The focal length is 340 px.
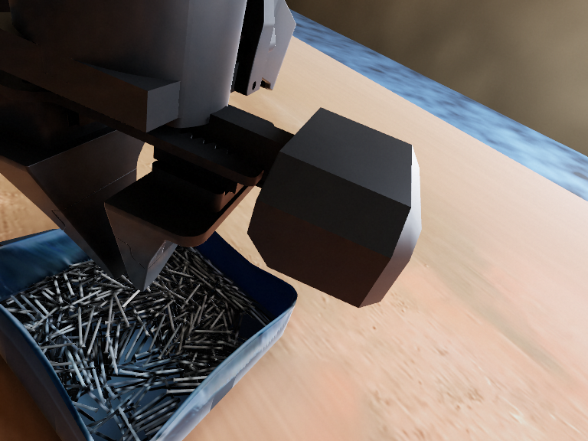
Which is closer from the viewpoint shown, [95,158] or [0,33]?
[0,33]

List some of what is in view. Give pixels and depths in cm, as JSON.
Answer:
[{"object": "blue nail tray", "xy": [210, 390], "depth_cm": 13.2}]

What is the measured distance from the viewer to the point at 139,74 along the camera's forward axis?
0.259ft

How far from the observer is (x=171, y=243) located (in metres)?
0.14

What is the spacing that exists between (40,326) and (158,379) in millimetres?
57

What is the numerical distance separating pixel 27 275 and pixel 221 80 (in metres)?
0.14

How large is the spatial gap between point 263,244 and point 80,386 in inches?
4.44

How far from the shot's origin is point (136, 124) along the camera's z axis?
7.9 centimetres

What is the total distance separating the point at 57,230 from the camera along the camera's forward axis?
159 millimetres

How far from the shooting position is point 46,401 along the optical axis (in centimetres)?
12.0

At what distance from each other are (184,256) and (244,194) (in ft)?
0.34

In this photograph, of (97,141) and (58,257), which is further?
(58,257)

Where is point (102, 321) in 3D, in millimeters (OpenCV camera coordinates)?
(-90, 48, 158)

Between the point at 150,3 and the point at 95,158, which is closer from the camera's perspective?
the point at 150,3

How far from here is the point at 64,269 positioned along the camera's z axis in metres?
0.17

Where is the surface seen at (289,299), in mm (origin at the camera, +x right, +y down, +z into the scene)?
(-3, 42, 180)

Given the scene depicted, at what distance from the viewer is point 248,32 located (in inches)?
4.24

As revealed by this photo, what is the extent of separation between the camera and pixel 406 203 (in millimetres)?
78
